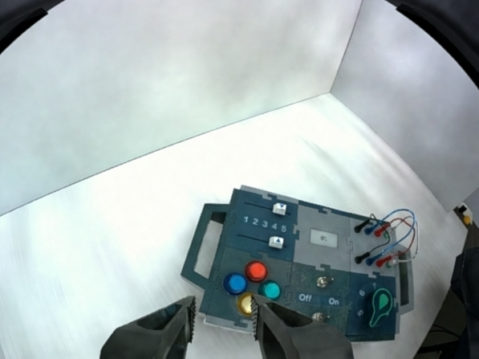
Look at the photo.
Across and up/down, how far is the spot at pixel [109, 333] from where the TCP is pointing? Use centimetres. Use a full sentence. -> The gripper is lined up with the spot at pixel [109, 333] once it moves 18.1 cm to the left and 19.0 cm down.
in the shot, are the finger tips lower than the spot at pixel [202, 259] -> Yep.
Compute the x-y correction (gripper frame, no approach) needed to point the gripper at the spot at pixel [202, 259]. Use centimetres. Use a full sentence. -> The gripper should go 3.5 cm to the left and 8.6 cm down.
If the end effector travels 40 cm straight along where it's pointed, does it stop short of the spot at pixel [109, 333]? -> Nope
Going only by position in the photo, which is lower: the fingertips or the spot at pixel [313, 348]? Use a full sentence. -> In the photo, the spot at pixel [313, 348] appears lower than the fingertips.
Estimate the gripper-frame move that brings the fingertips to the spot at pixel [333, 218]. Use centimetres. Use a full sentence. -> You'd move 18.7 cm to the right, 1.3 cm down and 23.6 cm forward.
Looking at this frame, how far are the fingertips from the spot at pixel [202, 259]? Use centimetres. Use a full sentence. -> Distance from the claw tips to the spot at pixel [202, 259] is estimated at 27.6 cm.
